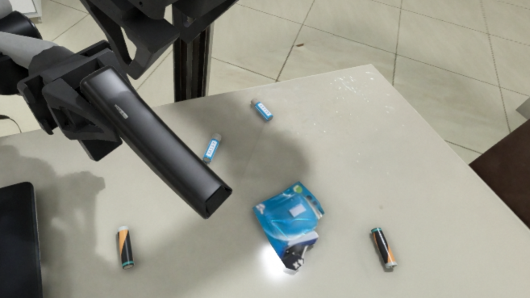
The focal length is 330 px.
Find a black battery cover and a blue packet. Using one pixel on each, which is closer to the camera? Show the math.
Black battery cover: pixel (106, 90), depth ≈ 29.2 cm
Blue packet: pixel (290, 224), depth ≈ 44.5 cm
Compare the depths: 29.2 < 44.5
Closer to the camera: black battery cover
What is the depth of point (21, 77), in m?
0.38
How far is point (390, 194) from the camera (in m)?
0.51
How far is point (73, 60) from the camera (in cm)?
33.7
